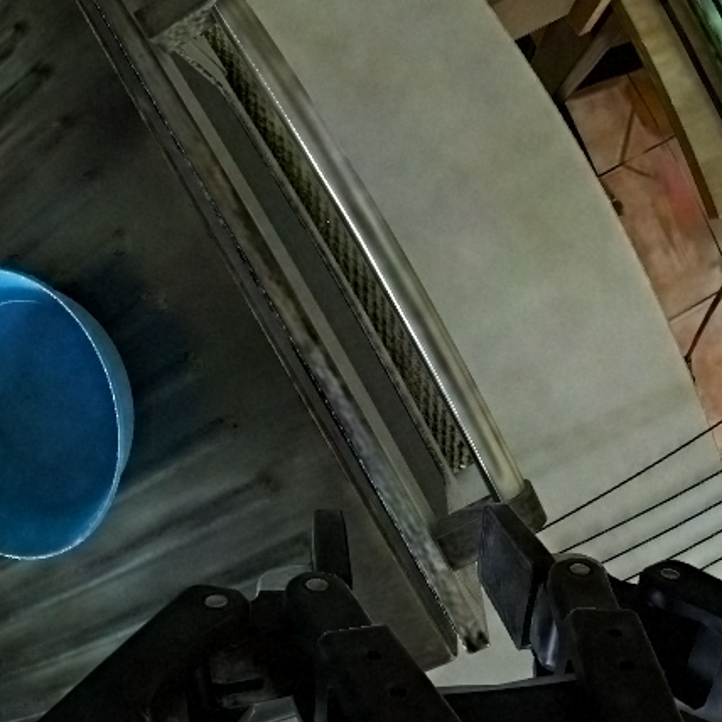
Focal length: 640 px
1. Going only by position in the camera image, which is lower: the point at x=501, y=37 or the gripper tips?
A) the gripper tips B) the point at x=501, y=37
A) the gripper tips
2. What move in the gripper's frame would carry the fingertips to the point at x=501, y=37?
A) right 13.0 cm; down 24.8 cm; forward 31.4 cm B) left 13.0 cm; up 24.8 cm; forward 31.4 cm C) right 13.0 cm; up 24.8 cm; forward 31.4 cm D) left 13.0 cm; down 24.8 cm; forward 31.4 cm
C) right 13.0 cm; up 24.8 cm; forward 31.4 cm
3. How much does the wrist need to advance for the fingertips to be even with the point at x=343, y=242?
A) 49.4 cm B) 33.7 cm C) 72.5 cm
B) 33.7 cm
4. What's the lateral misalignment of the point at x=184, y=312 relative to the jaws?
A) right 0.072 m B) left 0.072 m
B) left 0.072 m
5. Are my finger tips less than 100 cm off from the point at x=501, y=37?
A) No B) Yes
B) Yes
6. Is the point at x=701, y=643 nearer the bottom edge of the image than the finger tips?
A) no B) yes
B) yes
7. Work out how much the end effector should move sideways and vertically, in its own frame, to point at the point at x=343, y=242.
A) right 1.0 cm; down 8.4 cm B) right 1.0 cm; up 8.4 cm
B) right 1.0 cm; up 8.4 cm
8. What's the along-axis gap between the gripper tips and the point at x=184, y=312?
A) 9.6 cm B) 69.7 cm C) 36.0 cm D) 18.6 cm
A) 9.6 cm
